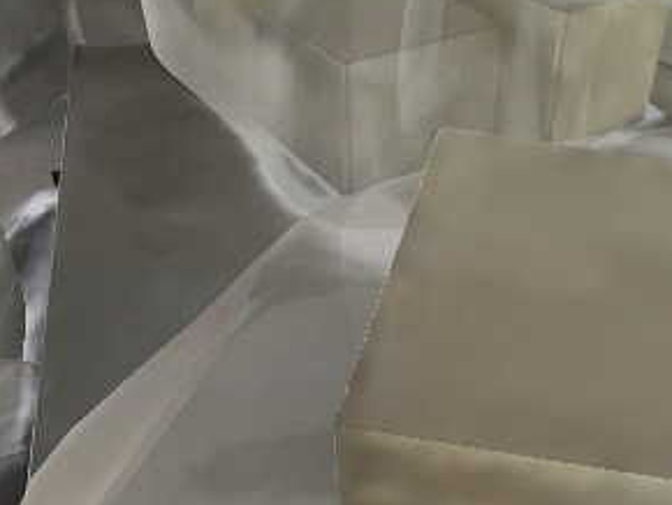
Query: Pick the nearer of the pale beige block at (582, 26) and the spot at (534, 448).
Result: spot at (534, 448)
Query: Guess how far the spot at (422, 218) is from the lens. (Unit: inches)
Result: 5.2
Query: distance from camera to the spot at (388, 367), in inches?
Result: 4.2
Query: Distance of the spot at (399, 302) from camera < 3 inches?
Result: no
